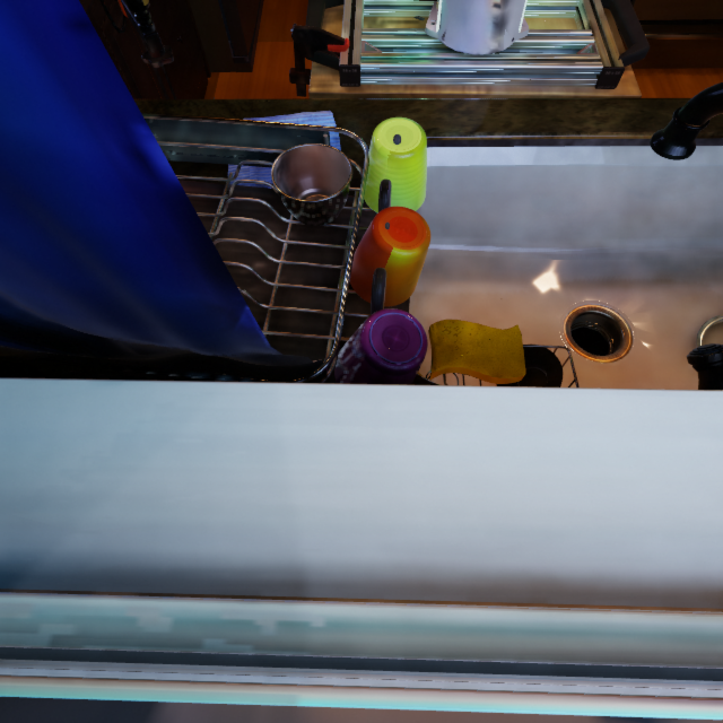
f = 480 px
grip width for the sink drain ... 11.4cm
distance the sink drain located at (600, 331) to the yellow sponge located at (505, 346) ... 35.4cm
the bowl located at (310, 167) measured width ... 8.7cm
which farther the yellow sponge or the faucet spout ... The yellow sponge
camera depth of the sink drain ... 85.8cm
